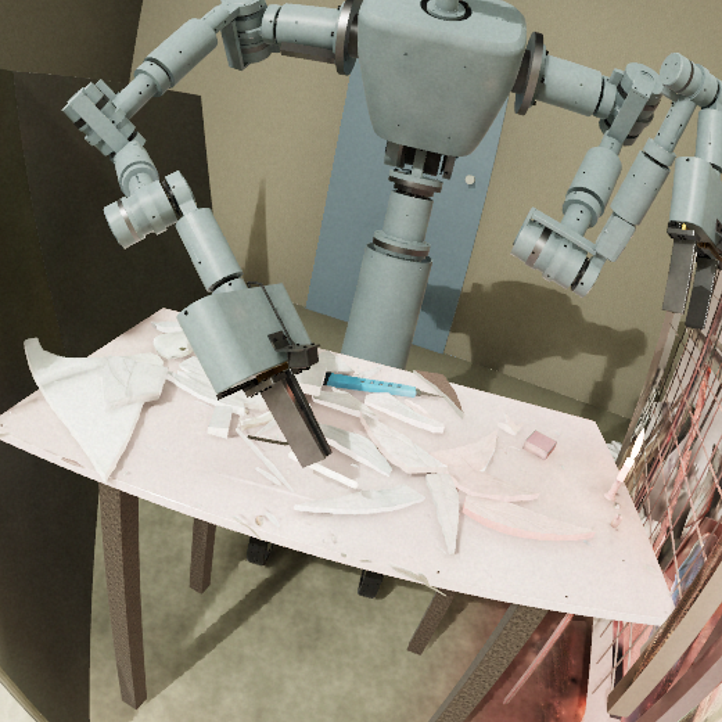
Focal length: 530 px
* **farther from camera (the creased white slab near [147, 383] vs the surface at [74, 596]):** the surface at [74, 596]
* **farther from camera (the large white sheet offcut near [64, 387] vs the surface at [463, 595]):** the surface at [463, 595]
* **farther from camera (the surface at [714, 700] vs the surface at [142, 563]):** the surface at [142, 563]
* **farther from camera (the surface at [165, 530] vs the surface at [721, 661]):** the surface at [165, 530]
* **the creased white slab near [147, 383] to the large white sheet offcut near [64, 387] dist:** 4.4 inches
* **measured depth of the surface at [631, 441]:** 47.4 inches
